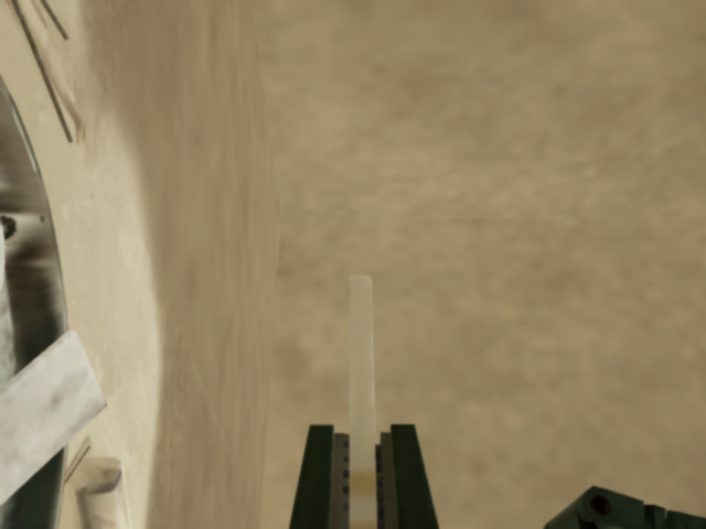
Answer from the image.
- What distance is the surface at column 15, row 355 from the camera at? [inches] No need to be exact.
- 13 inches
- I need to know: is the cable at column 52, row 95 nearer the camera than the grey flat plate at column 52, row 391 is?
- no
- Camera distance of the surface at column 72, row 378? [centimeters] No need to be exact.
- 33 centimeters
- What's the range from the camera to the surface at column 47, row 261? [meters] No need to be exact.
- 0.32 meters
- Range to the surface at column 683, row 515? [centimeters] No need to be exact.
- 22 centimeters
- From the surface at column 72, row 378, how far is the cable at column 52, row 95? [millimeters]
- 1039 millimeters
